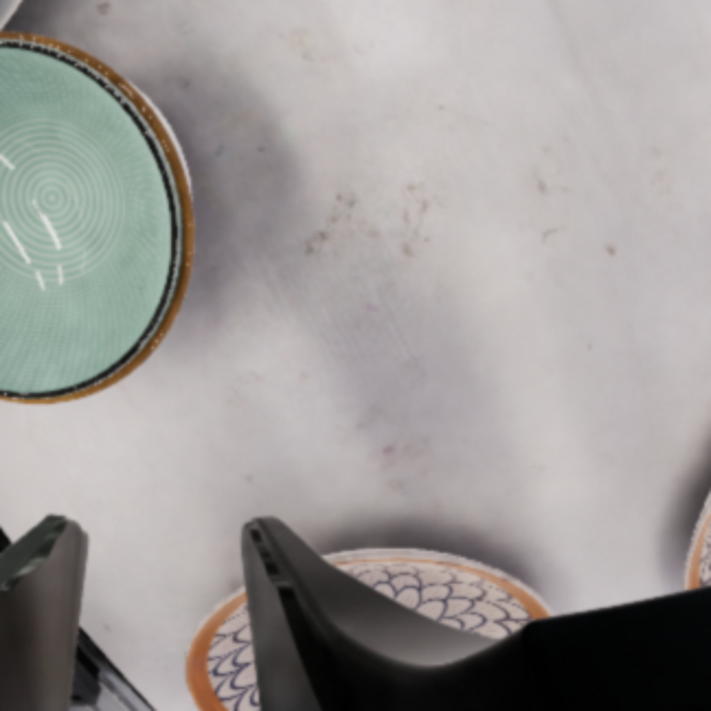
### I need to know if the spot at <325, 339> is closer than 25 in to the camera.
Yes.

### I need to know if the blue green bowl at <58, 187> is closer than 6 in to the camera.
No.

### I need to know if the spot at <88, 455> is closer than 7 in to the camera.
No.

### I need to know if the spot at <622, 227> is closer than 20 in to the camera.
Yes.

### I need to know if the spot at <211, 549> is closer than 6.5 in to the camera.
No.

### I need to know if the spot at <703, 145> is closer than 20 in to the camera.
Yes.

